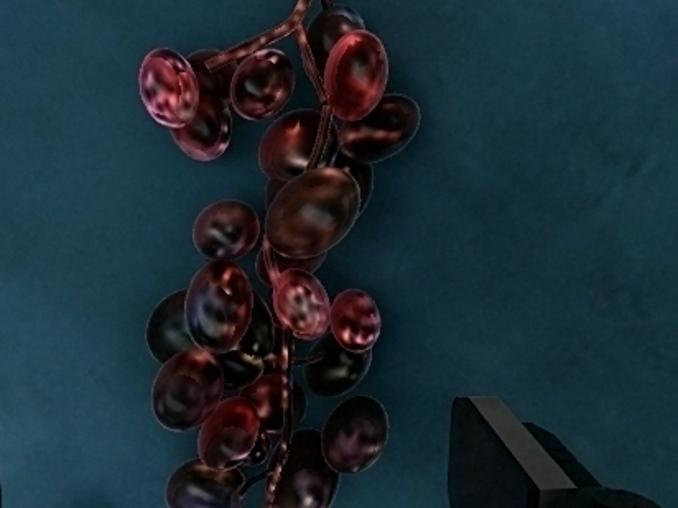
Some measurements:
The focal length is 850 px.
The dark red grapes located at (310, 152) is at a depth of 20.3 cm.
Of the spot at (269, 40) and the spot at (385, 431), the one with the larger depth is the spot at (385, 431).
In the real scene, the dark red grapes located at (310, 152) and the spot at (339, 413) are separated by 6.5 cm, point to point.
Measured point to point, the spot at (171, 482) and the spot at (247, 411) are 3.0 cm apart.
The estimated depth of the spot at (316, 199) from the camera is 18.5 cm.
